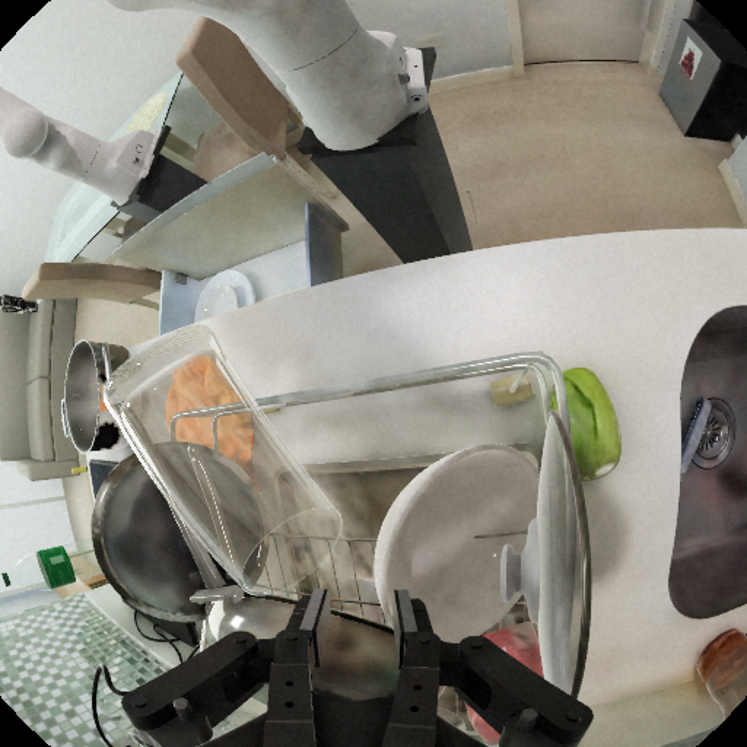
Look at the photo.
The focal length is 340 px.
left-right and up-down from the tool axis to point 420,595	right by 4.2 cm, down by 5.2 cm
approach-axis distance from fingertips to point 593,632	12.7 cm
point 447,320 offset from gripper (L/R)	right by 7.9 cm
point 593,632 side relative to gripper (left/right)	right
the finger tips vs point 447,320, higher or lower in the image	lower
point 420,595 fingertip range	11.6 cm
